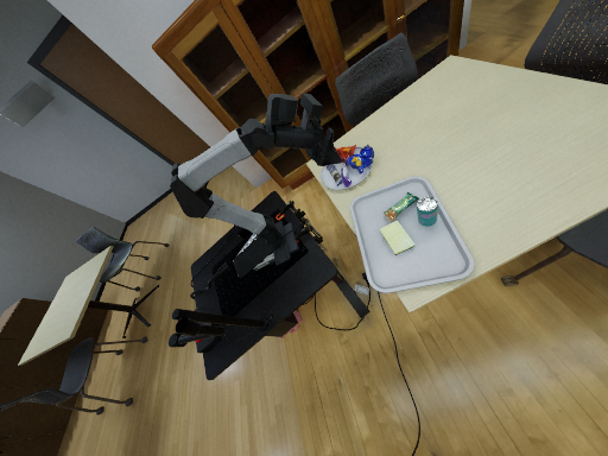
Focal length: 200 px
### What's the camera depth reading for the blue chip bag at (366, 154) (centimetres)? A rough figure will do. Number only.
90

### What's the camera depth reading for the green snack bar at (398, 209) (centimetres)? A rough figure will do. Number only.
74

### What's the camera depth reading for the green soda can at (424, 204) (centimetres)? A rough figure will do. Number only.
62

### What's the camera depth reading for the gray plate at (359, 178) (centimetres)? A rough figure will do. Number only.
93

